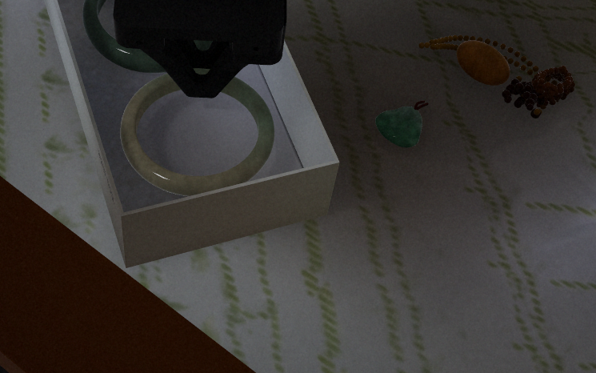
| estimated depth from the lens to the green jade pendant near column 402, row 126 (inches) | 19.9 |
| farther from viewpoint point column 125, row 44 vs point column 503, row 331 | point column 503, row 331 |
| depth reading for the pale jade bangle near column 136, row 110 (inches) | 18.5 |
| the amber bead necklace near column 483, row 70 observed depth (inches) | 20.7 |
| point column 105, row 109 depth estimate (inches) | 19.6 |
